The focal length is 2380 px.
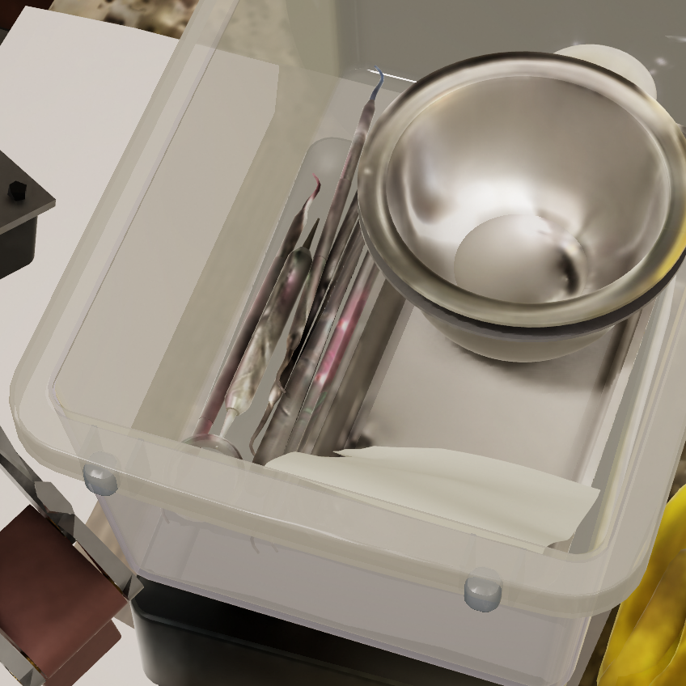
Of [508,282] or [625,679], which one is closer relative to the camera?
[625,679]

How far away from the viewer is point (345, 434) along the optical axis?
2.588 feet

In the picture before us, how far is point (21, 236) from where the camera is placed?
0.48 m

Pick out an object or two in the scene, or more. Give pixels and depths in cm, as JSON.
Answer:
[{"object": "thick metal instrument", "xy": [269, 337], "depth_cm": 80.5}, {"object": "tweezers", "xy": [290, 400], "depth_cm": 79.8}, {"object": "probe", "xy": [335, 211], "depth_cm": 83.7}, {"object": "round steel bowl", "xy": [516, 198], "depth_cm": 82.7}]

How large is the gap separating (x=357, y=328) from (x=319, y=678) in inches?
4.65

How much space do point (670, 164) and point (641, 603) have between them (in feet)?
0.47

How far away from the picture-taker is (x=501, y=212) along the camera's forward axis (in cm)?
82.6

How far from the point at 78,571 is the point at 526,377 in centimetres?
34.1

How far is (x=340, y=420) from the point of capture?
784mm

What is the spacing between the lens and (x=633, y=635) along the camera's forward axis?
0.75 metres

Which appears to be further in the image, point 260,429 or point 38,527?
point 260,429

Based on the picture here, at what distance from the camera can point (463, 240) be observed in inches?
32.30

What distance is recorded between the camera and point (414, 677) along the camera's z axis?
29.35 inches

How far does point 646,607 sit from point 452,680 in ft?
0.22

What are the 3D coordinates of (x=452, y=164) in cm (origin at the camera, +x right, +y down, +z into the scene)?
(3.8, -6.1, 81.7)

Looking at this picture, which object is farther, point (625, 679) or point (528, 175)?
point (528, 175)

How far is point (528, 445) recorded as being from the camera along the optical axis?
2.583 ft

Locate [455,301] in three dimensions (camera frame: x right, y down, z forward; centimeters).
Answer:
(3.6, -1.3, 74.9)
